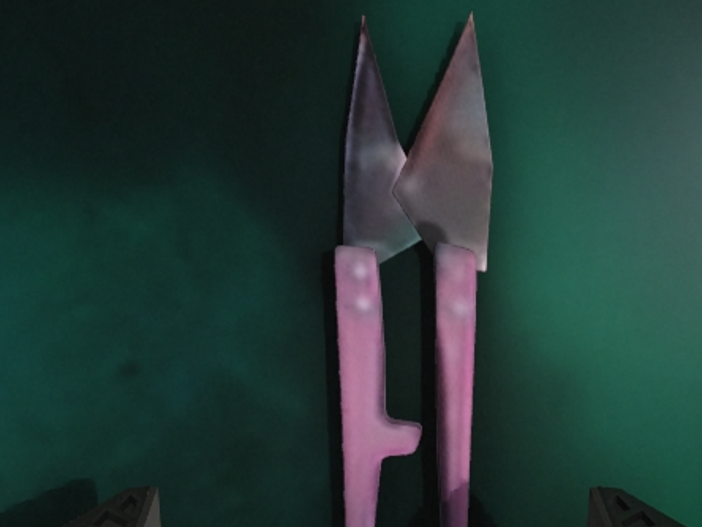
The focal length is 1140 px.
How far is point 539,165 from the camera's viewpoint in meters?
0.21

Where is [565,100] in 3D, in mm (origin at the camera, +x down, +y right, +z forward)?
(-30, 39, 212)

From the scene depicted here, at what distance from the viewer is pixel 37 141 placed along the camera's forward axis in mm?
215

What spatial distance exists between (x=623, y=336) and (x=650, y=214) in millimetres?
23

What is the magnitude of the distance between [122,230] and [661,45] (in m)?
0.10

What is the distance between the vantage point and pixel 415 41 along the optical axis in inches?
8.38

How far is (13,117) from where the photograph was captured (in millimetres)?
215

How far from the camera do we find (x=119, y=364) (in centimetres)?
21.3

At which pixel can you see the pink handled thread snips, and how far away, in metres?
[415,198], 0.207 metres

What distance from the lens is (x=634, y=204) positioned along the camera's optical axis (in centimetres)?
21.1

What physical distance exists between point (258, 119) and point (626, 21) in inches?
2.76

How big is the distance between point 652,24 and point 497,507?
9.3cm

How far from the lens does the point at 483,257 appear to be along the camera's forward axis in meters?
0.21

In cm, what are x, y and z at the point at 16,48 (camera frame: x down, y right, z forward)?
(-4.0, -6.2, 21.5)

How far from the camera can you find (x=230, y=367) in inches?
8.37
